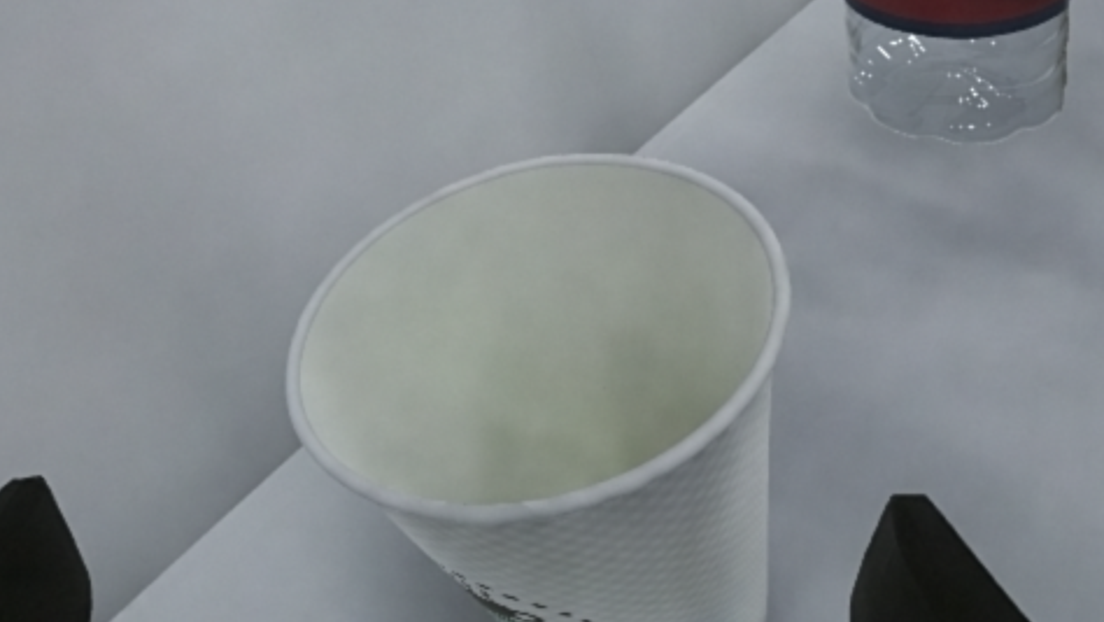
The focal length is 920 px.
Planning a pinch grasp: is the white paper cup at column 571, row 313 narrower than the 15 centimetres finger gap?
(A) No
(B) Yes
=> (B)
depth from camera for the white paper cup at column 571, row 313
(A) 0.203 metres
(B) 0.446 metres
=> (A)
